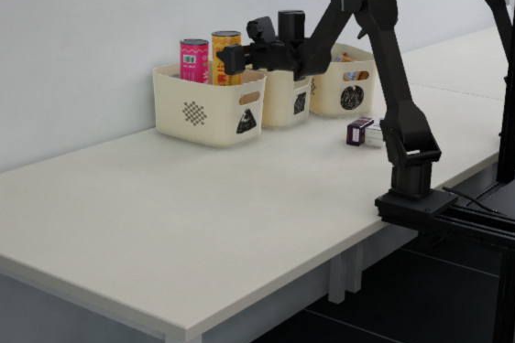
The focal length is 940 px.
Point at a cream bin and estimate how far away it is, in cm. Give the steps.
Position in the image: (180, 104)
Edge pixels: (154, 98), (262, 109)
Apparent span = sqrt((262 - 154)^2 + (109 - 98)^2) = 109 px
Actual span ≈ 24.8 cm
Depth = focal length * actual span / apparent span = 940 * 24.8 / 109 = 213.9 cm
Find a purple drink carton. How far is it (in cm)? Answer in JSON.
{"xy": [352, 134], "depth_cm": 215.6}
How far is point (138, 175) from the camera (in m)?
1.912
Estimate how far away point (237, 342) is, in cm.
272.9
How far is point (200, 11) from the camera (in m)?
2.334
